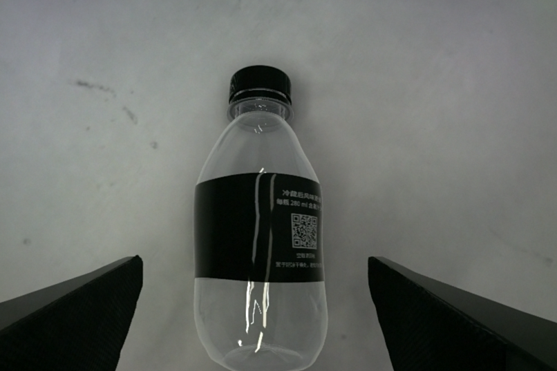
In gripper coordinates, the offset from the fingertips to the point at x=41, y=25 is 12.8 cm left, 13.4 cm up and 7.3 cm forward.
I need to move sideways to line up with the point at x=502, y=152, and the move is 14.1 cm right.
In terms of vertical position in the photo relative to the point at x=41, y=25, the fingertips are further down.
